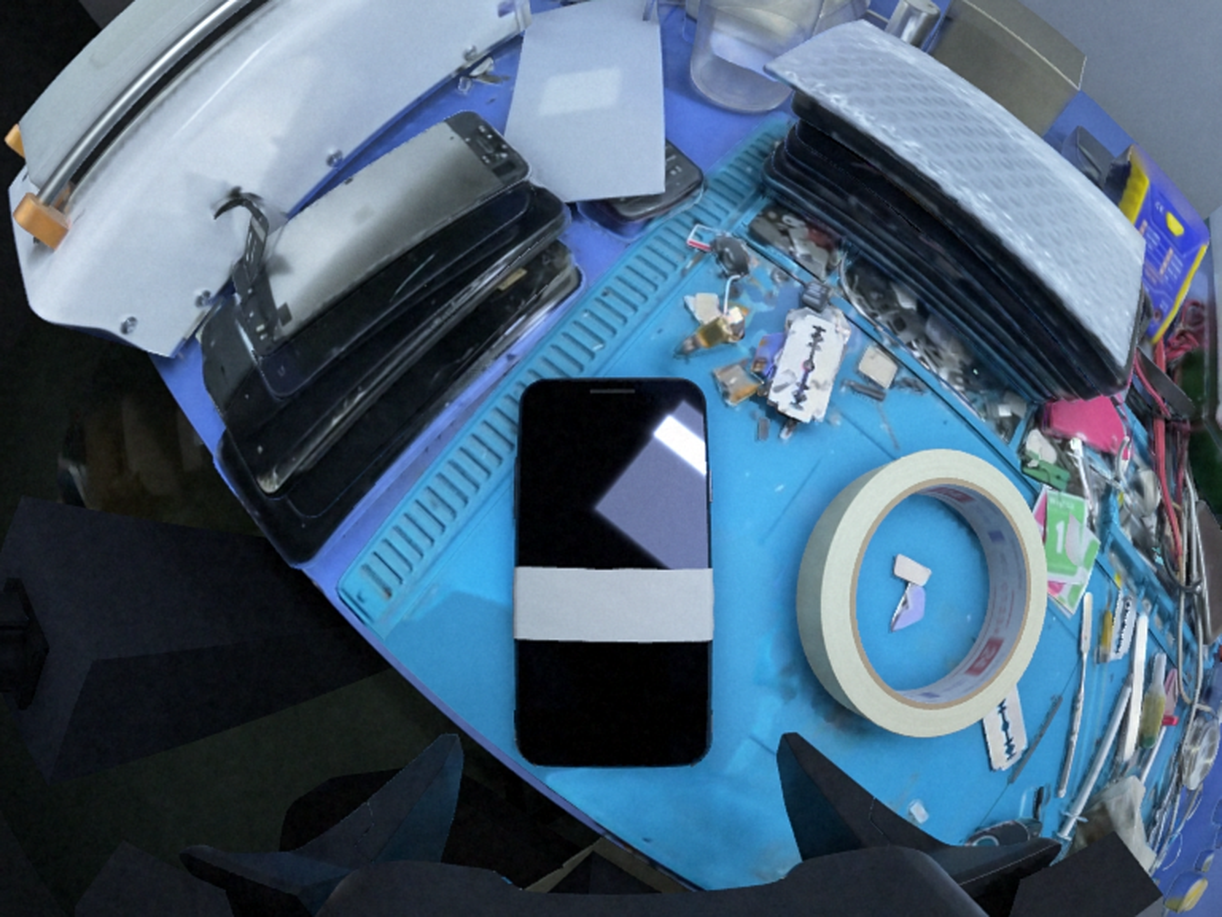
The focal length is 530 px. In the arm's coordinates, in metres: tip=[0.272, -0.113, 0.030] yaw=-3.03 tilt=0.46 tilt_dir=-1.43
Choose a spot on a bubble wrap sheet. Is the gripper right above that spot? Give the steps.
Bubble wrap sheet: pixel (1062, 230)
Where the gripper would land: (620, 714)
Offset right in the image ≈ 0.169 m
Offset up in the image ≈ 0.164 m
Image right, in the arm's axes = (cos(yaw), sin(yaw)) = (cos(-3.03), sin(-3.03)) = (-0.994, -0.111)
Image up, in the arm's axes = (-sin(yaw), cos(yaw)) = (0.111, -0.994)
Move = offset right * image right + offset up * image up = 0.169 * (-0.994, -0.111) + 0.164 * (0.111, -0.994) = (-0.150, -0.182) m
Target = tip + move = (0.272, -0.113) + (-0.150, -0.182) = (0.122, -0.295) m
Length of the move = sqrt((-0.150)^2 + (-0.182)^2) = 0.236 m
Lined up (within 0.02 m)? 0.236 >= 0.02, so no
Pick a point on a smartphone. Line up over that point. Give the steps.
Smartphone: pixel (602, 500)
Where the gripper would land: (620, 714)
Offset right in the image ≈ -0.006 m
Offset up in the image ≈ 0.074 m
Image right, in the arm's axes = (cos(yaw), sin(yaw)) = (cos(-3.03), sin(-3.03)) = (-0.994, -0.111)
Image up, in the arm's axes = (-sin(yaw), cos(yaw)) = (0.111, -0.994)
Move = offset right * image right + offset up * image up = -0.006 * (-0.994, -0.111) + 0.074 * (0.111, -0.994) = (0.014, -0.073) m
Target = tip + move = (0.272, -0.113) + (0.014, -0.073) = (0.286, -0.186) m
Length of the move = sqrt(0.014^2 + (-0.073)^2) = 0.074 m
Lined up already (within 0.02 m)? 0.074 >= 0.02, so no
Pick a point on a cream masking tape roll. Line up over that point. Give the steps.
Cream masking tape roll: pixel (825, 613)
Where the gripper would land: (620, 714)
Offset right in the image ≈ 0.065 m
Offset up in the image ≈ 0.034 m
Image right, in the arm's axes = (cos(yaw), sin(yaw)) = (cos(-3.03), sin(-3.03)) = (-0.994, -0.111)
Image up, in the arm's axes = (-sin(yaw), cos(yaw)) = (0.111, -0.994)
Move = offset right * image right + offset up * image up = 0.065 * (-0.994, -0.111) + 0.034 * (0.111, -0.994) = (-0.061, -0.041) m
Target = tip + move = (0.272, -0.113) + (-0.061, -0.041) = (0.211, -0.154) m
Length of the move = sqrt((-0.061)^2 + (-0.041)^2) = 0.073 m
Lined up already (within 0.02 m)? 0.073 >= 0.02, so no
